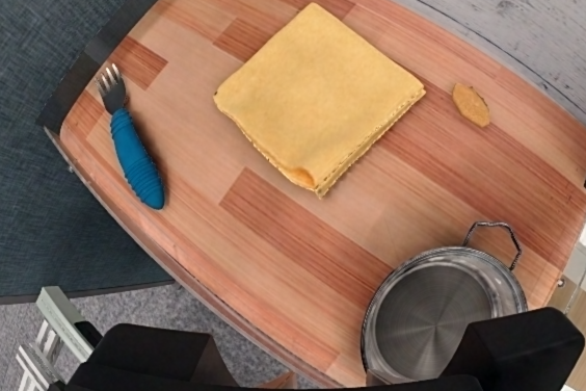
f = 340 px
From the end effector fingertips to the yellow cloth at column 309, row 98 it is one hundred sixty-four millimetres.
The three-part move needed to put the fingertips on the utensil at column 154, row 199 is one hundred fourteen millimetres left, fifty-eight millimetres up and eighty-seven millimetres forward.
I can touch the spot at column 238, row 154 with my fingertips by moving fifty-seven millimetres left, eighty-three millimetres up and one hundred six millimetres forward.
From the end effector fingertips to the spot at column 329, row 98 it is one hundred sixty-three millimetres.
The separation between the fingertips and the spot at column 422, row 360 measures seventy-three millimetres.
